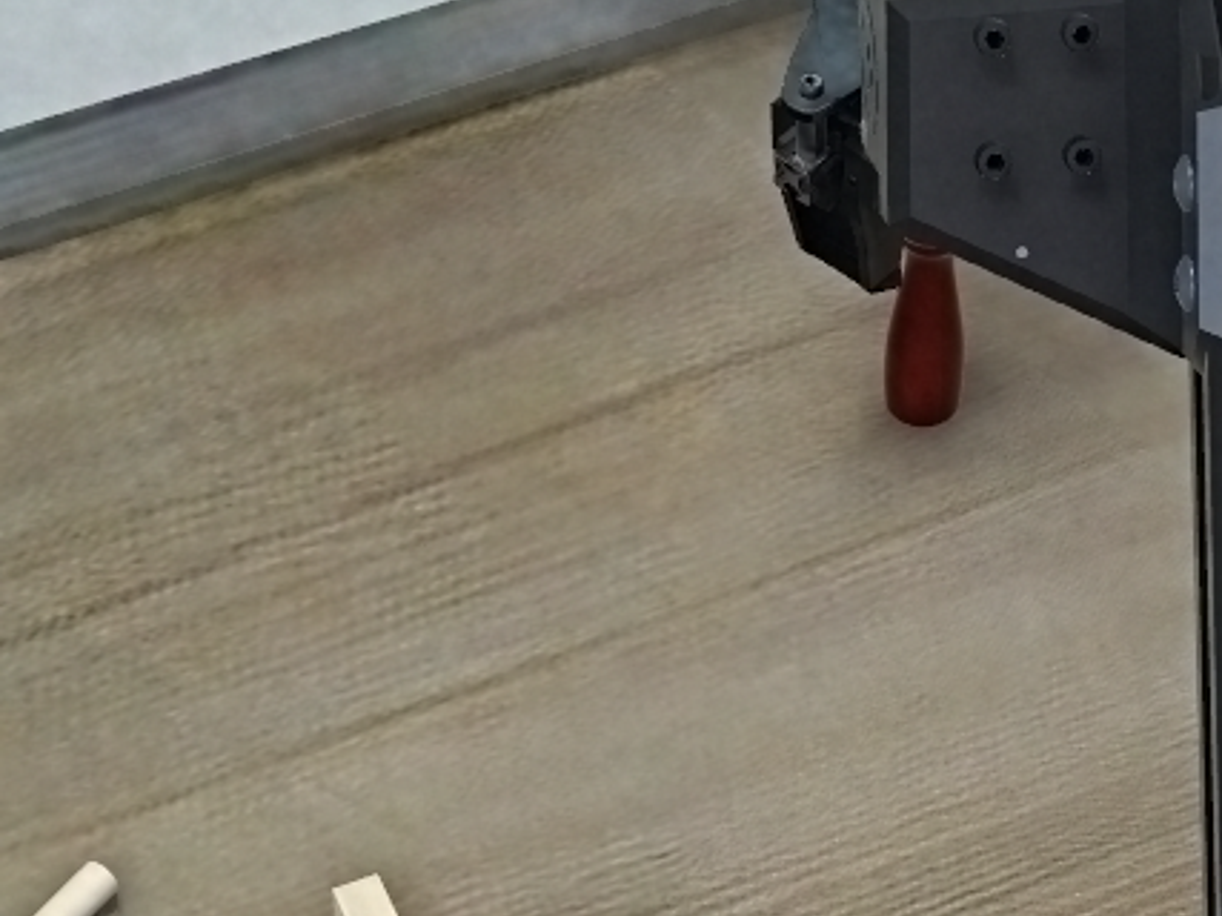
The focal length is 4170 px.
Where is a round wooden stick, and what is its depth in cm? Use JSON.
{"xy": [81, 894], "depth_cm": 89.0}
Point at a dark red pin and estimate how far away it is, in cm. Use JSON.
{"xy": [931, 342], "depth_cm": 96.6}
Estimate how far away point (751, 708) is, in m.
0.94
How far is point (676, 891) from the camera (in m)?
0.91
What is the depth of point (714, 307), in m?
1.01
